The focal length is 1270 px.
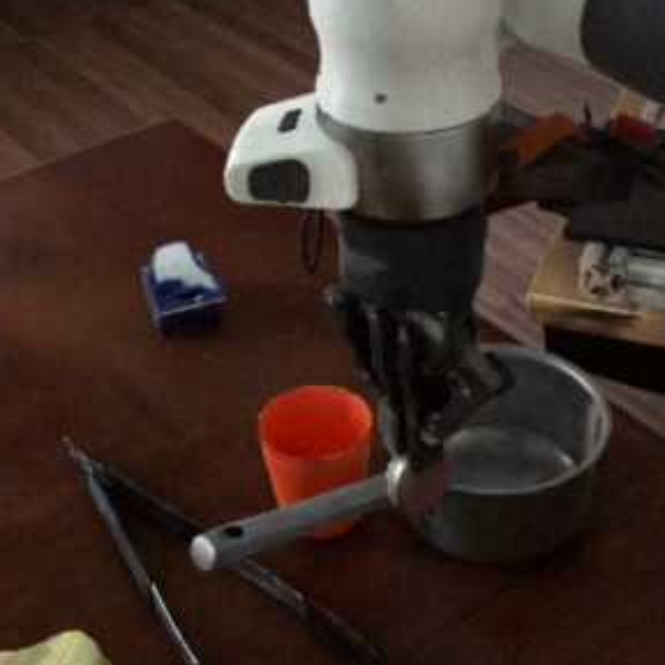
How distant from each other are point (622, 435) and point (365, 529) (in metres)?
0.210

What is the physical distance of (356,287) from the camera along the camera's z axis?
2.068 feet

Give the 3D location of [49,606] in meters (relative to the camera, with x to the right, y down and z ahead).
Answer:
(-0.186, 0.180, 0.846)

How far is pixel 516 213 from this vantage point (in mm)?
2643

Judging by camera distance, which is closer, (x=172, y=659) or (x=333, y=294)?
(x=333, y=294)

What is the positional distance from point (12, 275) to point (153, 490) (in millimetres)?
338

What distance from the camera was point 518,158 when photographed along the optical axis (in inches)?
23.70

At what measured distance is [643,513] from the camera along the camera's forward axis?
879 mm

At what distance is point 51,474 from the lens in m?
0.950

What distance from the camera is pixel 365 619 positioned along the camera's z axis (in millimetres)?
820

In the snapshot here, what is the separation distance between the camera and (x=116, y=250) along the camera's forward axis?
1196mm

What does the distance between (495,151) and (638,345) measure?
51.9 cm

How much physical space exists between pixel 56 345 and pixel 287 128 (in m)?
0.532

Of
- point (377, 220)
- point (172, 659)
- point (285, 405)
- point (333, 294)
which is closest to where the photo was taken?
point (377, 220)

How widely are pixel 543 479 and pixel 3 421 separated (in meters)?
0.422

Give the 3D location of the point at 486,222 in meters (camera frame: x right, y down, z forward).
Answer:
(0.077, -0.055, 0.629)

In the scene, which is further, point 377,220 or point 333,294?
point 333,294

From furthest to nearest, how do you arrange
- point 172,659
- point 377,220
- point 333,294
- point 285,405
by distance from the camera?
1. point 285,405
2. point 172,659
3. point 333,294
4. point 377,220

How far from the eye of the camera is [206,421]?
98.8 centimetres

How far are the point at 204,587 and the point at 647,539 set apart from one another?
29.9 cm

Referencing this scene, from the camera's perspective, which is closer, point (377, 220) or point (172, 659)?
point (377, 220)

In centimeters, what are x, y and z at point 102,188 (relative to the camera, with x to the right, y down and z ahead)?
(-23.5, -14.8, 129.5)

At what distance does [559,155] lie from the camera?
621 millimetres
